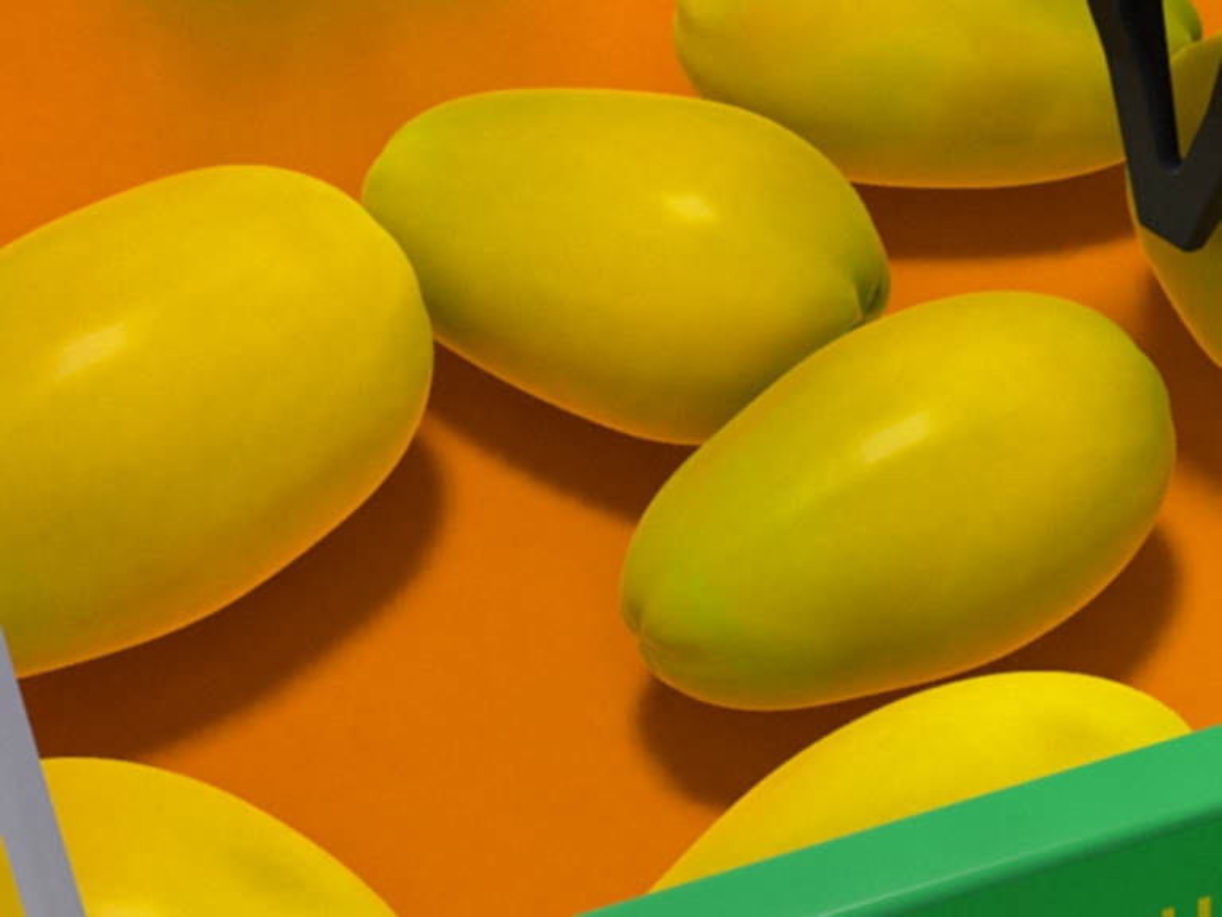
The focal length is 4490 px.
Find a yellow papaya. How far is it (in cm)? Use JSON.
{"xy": [802, 585], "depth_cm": 79.1}
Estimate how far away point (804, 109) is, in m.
0.884
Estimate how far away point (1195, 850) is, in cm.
69.3
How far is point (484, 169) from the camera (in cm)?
85.2
